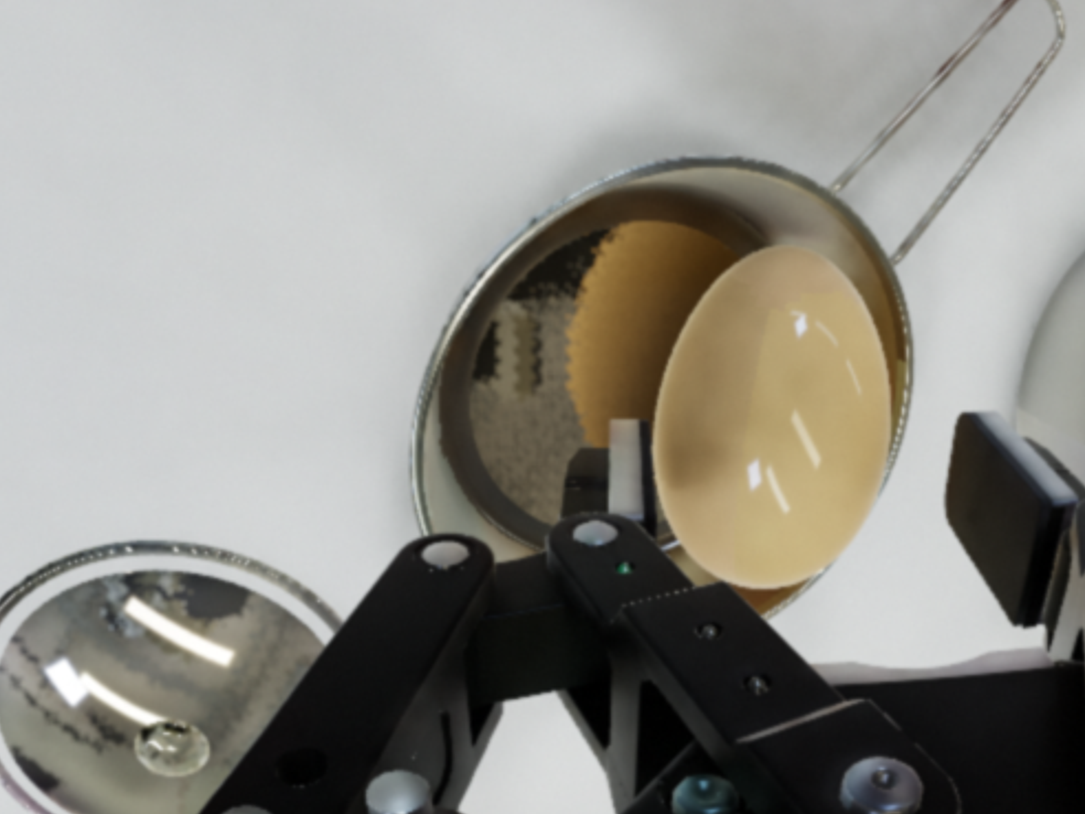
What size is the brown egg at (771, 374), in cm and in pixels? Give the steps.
Physical size ≈ 6.2 cm
Opposite edges: (771, 247), (771, 588)
Apparent size = 588 - 247 = 341 px
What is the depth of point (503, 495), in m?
0.190
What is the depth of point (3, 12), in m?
0.133
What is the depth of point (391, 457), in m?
0.180
